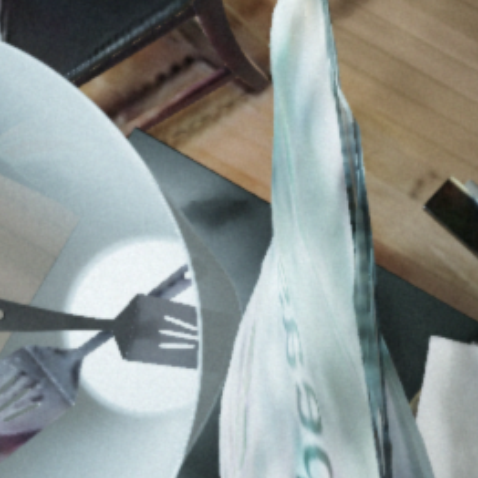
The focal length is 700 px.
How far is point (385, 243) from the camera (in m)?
1.39
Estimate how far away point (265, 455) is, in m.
0.15
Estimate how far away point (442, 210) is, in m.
1.30
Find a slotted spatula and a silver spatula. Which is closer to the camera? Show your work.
Slotted spatula: pixel (51, 389), depth ~ 48.7 cm
Silver spatula: pixel (137, 345), depth ~ 55.4 cm
Depths: 48.7 < 55.4
Answer: slotted spatula
